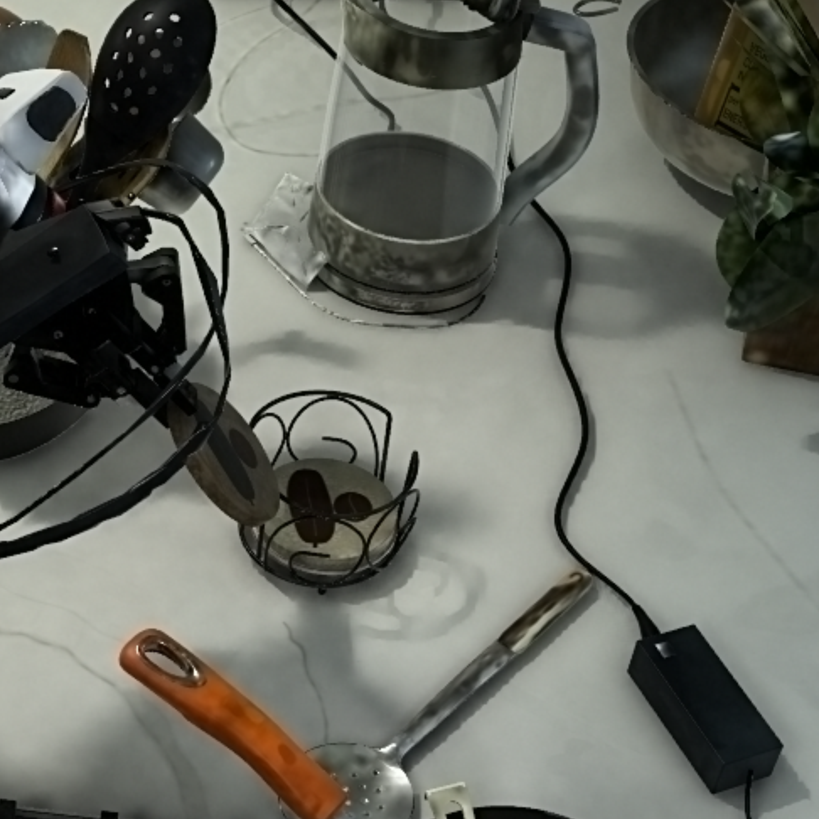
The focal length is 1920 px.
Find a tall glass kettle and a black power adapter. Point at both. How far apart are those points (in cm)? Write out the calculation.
Tall glass kettle: at (442, 64), depth ≈ 137.0 cm
Black power adapter: at (723, 752), depth ≈ 120.1 cm
Difference across the image ≈ 50.2 cm
Depth difference = 137.0 − 120.1 = 16.9 cm
Total distance = √(difference across the image² + depth difference²) = √(50.2² + 16.9²) = 53.0 cm
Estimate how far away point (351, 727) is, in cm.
122.8
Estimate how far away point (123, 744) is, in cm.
120.1
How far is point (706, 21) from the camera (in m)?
1.74
